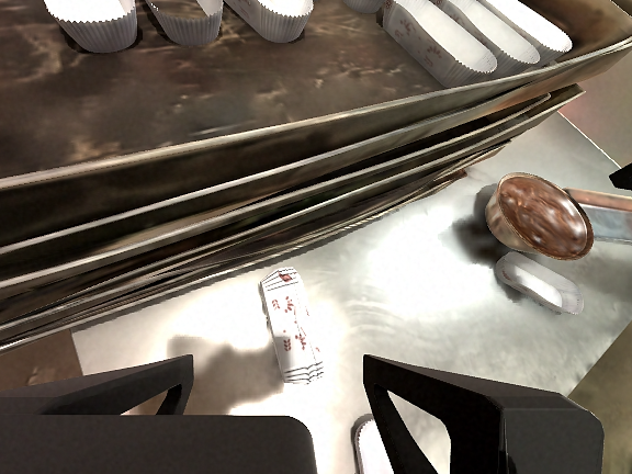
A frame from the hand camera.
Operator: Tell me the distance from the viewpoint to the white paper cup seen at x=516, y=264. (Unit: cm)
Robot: 54.8 cm.
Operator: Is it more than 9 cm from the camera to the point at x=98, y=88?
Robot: Yes.
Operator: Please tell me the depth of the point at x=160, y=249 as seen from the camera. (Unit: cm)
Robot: 25.9 cm.
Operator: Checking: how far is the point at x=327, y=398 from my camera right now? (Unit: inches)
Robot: 14.2 in.
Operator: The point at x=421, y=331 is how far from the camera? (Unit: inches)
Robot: 17.3 in.
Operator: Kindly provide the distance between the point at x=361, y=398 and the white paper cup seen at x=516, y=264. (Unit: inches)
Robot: 15.6 in.
